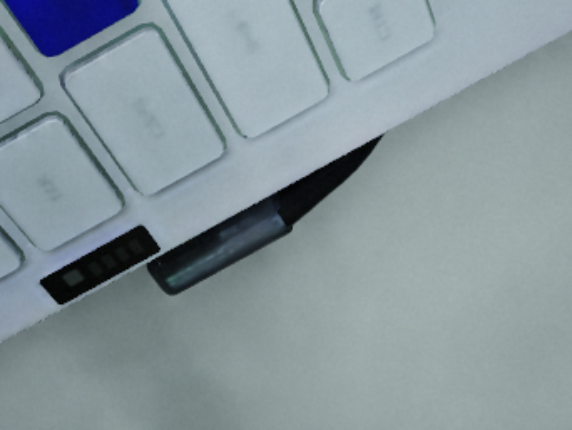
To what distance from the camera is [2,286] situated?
139mm

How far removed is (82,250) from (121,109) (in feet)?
0.086

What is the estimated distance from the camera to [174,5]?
120mm

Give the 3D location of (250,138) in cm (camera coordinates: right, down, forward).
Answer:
(-0.6, -1.2, 13.5)

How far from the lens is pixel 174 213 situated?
14.1 cm

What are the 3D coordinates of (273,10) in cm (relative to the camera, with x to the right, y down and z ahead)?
(-0.2, -2.8, 12.4)

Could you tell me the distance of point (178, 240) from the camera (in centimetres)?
14.4

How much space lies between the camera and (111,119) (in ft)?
0.415

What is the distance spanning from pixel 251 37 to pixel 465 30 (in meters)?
0.035

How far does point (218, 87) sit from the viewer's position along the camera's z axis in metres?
0.129

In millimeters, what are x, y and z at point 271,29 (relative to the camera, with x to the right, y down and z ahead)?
(-2, -26, 126)

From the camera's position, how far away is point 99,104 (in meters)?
0.125

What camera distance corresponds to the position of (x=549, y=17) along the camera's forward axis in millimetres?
141

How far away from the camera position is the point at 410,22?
0.132m

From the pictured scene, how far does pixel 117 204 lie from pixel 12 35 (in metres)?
0.030

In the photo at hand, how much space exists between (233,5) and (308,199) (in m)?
0.040

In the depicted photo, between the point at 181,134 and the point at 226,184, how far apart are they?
0.013 metres
